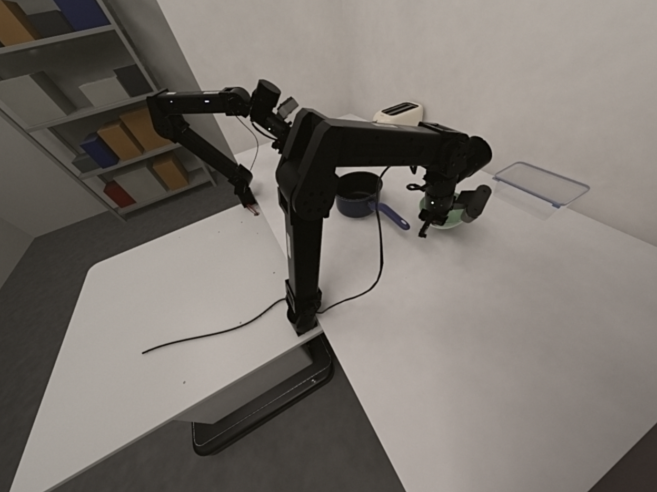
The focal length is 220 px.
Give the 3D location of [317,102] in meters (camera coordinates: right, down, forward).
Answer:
(-0.065, -0.820, 1.265)

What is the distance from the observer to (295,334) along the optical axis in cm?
54.1

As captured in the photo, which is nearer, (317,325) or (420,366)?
(420,366)

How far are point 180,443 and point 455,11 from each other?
1.973m

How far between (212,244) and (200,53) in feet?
2.724

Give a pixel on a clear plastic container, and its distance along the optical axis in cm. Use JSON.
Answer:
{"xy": [523, 184], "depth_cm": 61.0}

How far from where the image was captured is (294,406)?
105.0cm

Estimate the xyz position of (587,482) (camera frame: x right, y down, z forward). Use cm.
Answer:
(35.7, 32.8, 30.0)

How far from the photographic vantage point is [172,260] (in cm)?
79.2

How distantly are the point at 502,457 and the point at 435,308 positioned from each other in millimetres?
243

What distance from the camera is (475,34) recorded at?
2.096ft

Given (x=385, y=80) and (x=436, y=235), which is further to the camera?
(x=385, y=80)

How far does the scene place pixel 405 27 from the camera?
819 millimetres

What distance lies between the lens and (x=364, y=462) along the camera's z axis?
884mm

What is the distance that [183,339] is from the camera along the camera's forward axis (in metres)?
0.573

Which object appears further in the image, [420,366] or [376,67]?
[376,67]

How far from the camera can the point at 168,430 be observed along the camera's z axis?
106.7cm

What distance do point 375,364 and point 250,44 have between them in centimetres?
134.1
